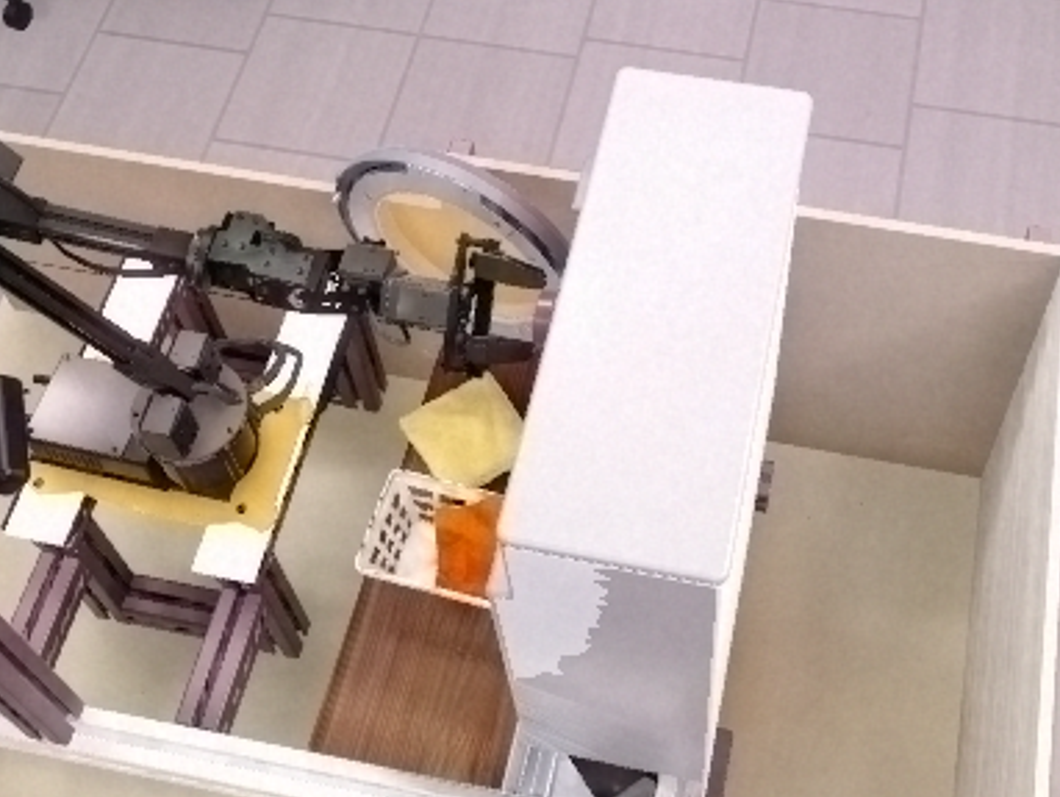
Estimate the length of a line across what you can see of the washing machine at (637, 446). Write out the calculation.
Real size ≈ 54.9 cm
Edge pixels: (584, 758), (700, 77)
Size in pixels = √((700 − 584)² + (758 − 77)²) = 691 px
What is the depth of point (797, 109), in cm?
112.1
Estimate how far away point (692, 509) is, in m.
0.95
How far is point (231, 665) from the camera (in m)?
1.37
